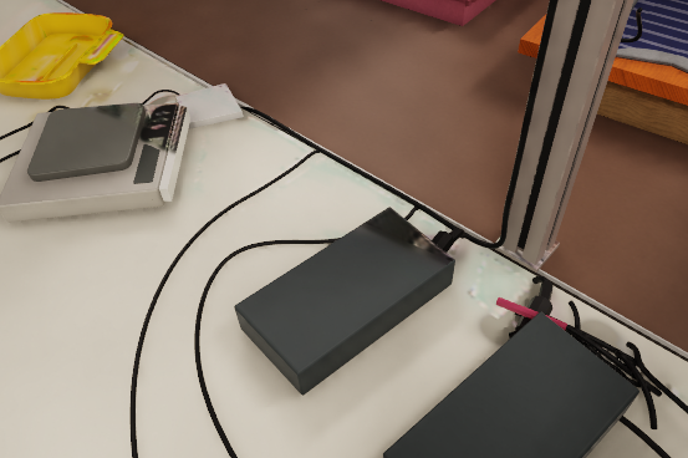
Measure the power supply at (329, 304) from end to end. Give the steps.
True span ≈ 18.8 cm
Opposite edges: (263, 354), (424, 234)
Span in pixels = √((424 - 263)² + (354 - 234)²) = 201 px
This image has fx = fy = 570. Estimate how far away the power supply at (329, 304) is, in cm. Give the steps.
Distance = focal length × true span / span in pixels = 570 × 18.8 / 201 = 53.3 cm
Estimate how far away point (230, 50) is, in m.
0.892
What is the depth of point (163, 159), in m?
0.661
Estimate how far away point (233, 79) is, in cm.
83.4
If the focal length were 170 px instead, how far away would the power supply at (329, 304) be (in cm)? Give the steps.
Distance = focal length × true span / span in pixels = 170 × 18.8 / 201 = 15.9 cm
